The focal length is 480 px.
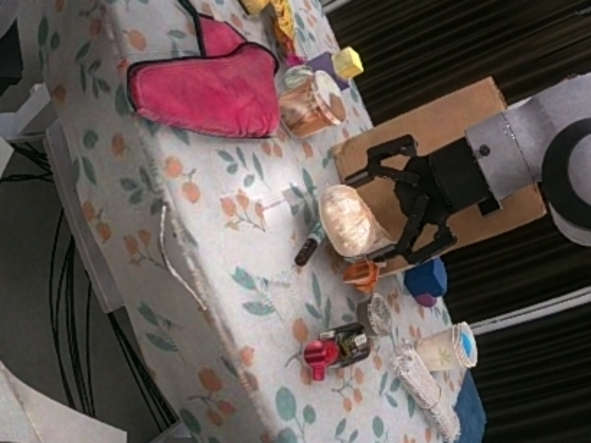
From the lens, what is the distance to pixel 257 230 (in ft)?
1.646

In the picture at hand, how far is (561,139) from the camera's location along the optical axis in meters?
0.354

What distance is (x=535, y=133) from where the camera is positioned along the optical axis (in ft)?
1.422

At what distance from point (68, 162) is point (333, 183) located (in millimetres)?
751

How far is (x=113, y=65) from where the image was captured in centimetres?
41.5

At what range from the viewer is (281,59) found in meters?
0.680

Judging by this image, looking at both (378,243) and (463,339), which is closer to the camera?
(378,243)

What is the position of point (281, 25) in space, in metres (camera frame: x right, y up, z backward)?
(-0.023, 0.282, -0.648)

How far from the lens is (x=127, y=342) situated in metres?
1.120

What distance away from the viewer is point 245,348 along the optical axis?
42.7cm

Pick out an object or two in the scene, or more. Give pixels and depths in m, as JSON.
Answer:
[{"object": "small yellow block", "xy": [342, 65], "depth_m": 0.704}, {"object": "dark bottle", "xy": [352, 336], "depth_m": 0.529}, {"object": "colourful feather shuttlecock", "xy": [286, 33], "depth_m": 0.652}]

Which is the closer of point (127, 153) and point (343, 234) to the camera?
point (127, 153)

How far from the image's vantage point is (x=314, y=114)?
599 mm

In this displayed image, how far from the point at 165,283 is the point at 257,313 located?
0.305 feet

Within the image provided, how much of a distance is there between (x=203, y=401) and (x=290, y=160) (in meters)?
0.313

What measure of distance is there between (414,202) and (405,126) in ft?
0.566

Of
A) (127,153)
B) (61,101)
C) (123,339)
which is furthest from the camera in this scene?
(123,339)

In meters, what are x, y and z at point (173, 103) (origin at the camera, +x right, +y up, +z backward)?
(-0.114, 0.107, -0.421)
